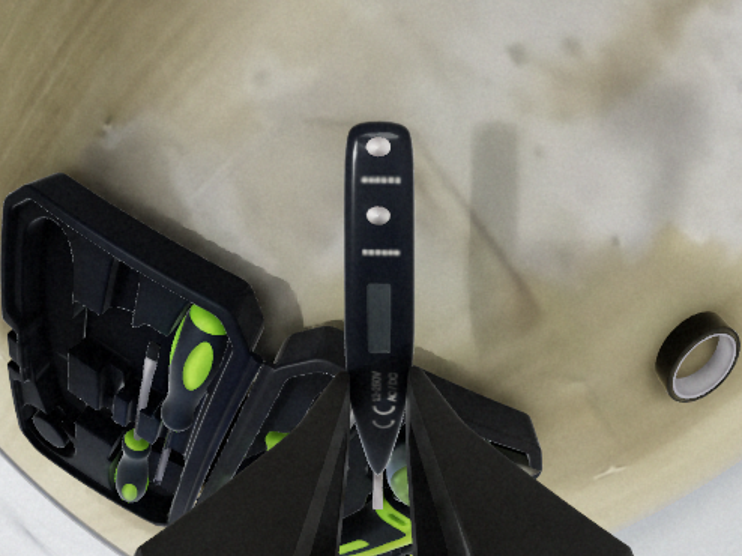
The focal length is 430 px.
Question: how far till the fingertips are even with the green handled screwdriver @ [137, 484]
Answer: about 2.2 in

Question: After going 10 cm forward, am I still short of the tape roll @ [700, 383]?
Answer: no

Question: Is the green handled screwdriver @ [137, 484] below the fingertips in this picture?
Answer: yes

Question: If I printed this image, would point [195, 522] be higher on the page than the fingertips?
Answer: no

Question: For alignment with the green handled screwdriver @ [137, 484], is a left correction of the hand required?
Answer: yes

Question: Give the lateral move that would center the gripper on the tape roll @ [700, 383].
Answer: 7.3 in right

